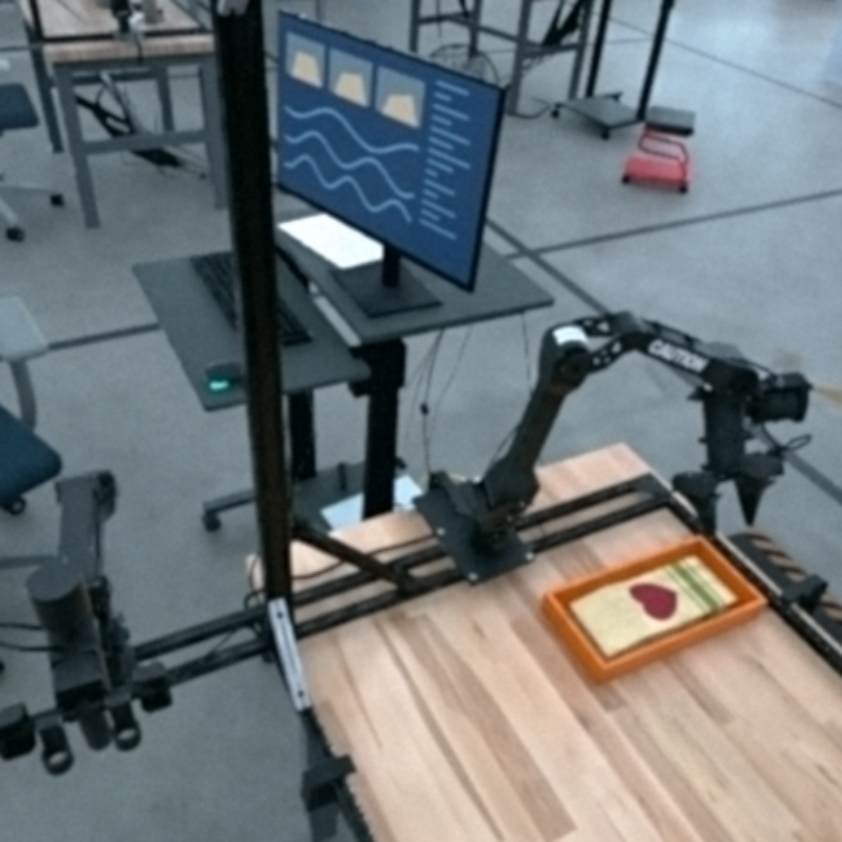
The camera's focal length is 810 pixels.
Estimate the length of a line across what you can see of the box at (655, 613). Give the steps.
True size ≈ 16.1 cm
Opposite edges: (633, 560), (673, 653)
Size in pixels = √((673 - 633)² + (653 - 560)²) = 101 px
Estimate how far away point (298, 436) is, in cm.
242.4
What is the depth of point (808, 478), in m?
2.832
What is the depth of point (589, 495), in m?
1.442
